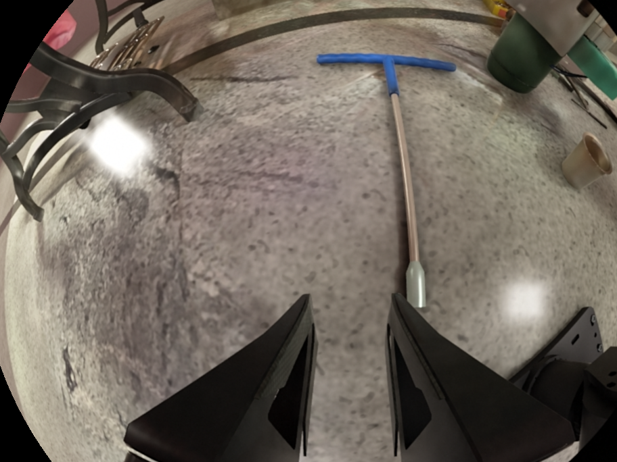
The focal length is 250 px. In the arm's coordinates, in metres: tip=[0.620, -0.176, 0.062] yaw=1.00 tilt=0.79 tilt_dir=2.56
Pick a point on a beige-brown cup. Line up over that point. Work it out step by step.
Beige-brown cup: pixel (575, 169)
Spot straight below the gripper: (348, 308)
Error right in the image ≈ 0.265 m
Error up in the image ≈ 0.128 m
Image right, in the arm's axes = (cos(yaw), sin(yaw)) = (cos(1.00), sin(1.00)) = (0.540, 0.841)
Image up, in the arm's axes = (-sin(yaw), cos(yaw)) = (-0.841, 0.540)
Move = error right · image right + error up · image up = 0.265 · (0.540, 0.841) + 0.128 · (-0.841, 0.540) = (0.035, 0.292) m
Goal = tip + move = (0.620, -0.176) + (0.035, 0.292) = (0.655, 0.116) m
Distance to move = √(0.035² + 0.292²) = 0.294 m
Already lined up (within 0.02 m)? 0.294 ≥ 0.02, so no
